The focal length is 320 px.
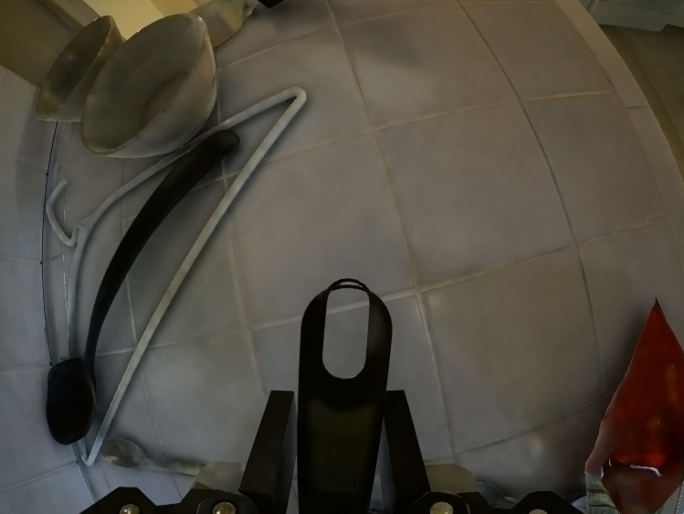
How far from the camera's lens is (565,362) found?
16.3 centimetres

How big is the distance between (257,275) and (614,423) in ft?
0.760

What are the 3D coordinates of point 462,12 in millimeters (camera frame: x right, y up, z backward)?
(104, 211, -207)

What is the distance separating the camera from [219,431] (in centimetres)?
19.7

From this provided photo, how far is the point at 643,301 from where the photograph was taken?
15.6 centimetres

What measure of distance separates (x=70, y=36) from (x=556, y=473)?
2.515ft

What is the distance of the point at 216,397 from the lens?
20.1 centimetres

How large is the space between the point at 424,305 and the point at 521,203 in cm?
9.2

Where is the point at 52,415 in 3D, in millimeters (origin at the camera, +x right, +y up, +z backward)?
(-290, -158, -199)

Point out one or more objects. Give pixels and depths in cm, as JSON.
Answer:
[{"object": "black serving spoon", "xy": [73, 402], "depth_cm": 21.6}, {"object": "round container", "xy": [153, 68], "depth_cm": 23.1}, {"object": "black container", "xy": [327, 401], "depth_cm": 7.5}, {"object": "white hanger", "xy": [82, 236], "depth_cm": 23.7}, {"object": "metal spoon", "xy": [135, 456], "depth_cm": 20.5}]

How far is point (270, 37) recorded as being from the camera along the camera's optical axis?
0.769 feet

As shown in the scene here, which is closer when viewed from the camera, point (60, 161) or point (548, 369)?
point (548, 369)

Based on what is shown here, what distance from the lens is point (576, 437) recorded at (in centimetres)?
15.3

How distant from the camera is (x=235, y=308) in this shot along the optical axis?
206 mm

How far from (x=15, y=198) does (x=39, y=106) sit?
0.110 m

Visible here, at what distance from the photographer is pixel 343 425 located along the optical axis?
0.073 metres

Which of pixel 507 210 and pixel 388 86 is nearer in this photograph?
pixel 507 210

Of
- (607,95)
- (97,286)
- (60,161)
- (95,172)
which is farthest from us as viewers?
(60,161)
